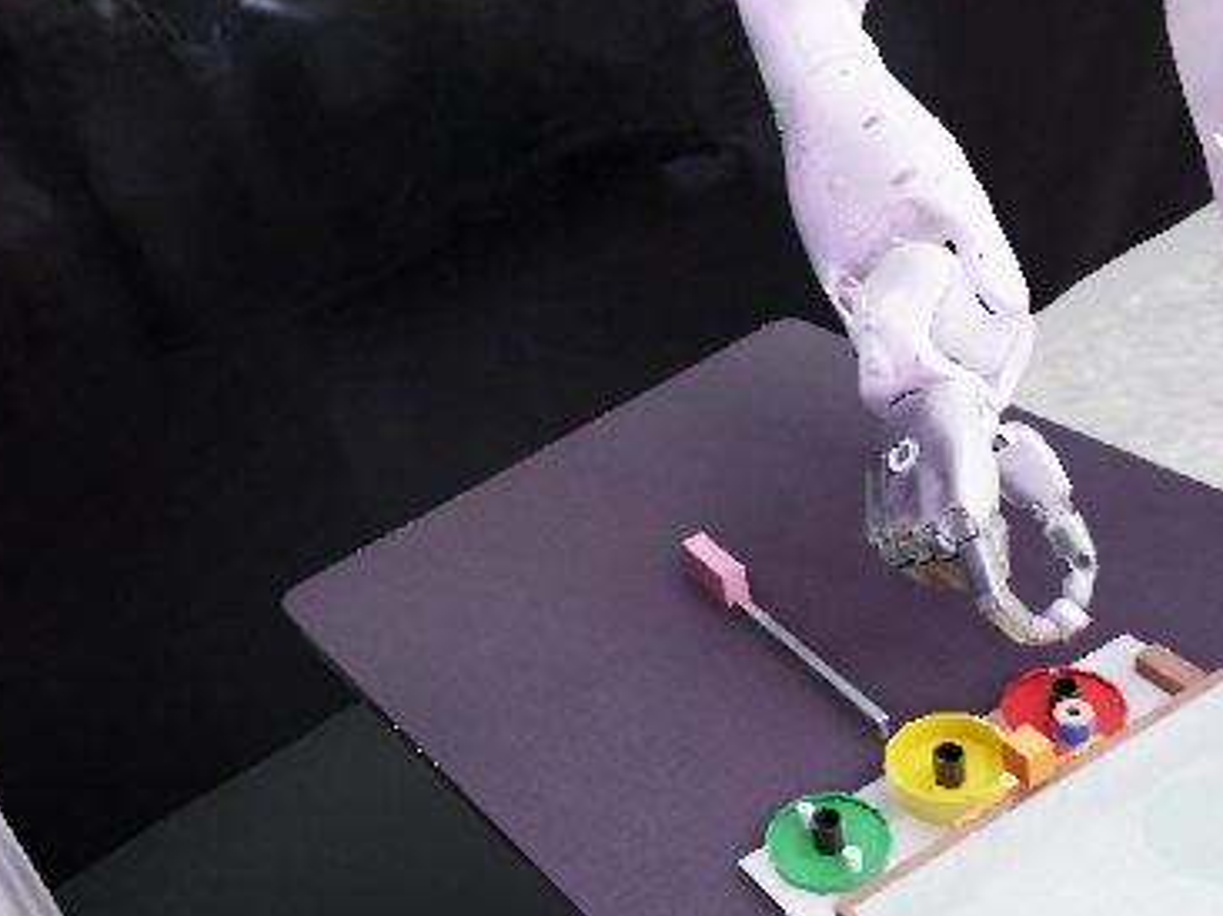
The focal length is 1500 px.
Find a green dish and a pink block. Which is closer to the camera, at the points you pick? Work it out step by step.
Green dish: at (820, 847), depth ≈ 89.9 cm
Pink block: at (720, 566), depth ≈ 110.9 cm
Compare the depths: 89.9 < 110.9
Closer: green dish
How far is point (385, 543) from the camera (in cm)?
129.9
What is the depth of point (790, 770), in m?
0.976
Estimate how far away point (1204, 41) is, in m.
0.876
